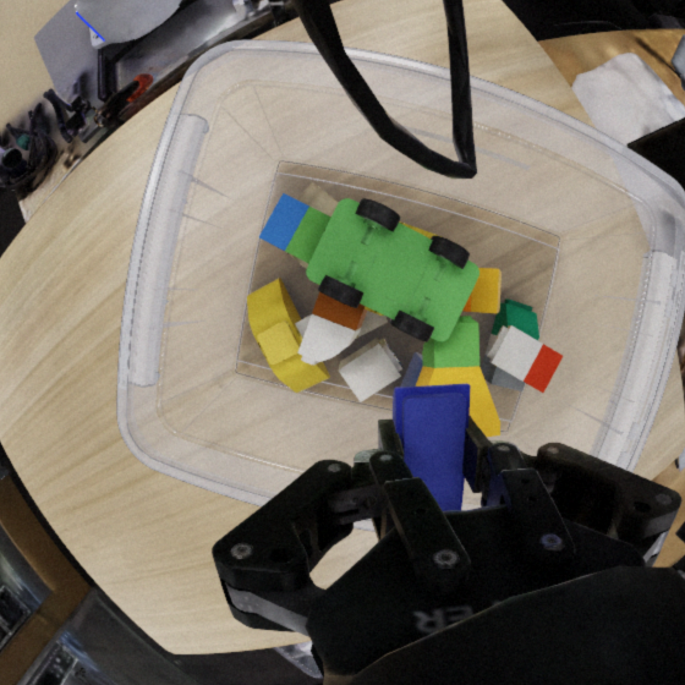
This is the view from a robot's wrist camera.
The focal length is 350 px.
estimated 3D distance, the green toy car at 373,252 to the small white box at 0,168 ... 62.7 centimeters
object width the green toy car at 373,252 ... 5.3 centimeters
the small white block at 377,354 z distance from camera ... 27.4 centimeters
nearer item, the green toy car at 373,252 vs the small white box at 0,168 ... The green toy car
the green toy car at 373,252 longest dimension ... 9.4 centimeters
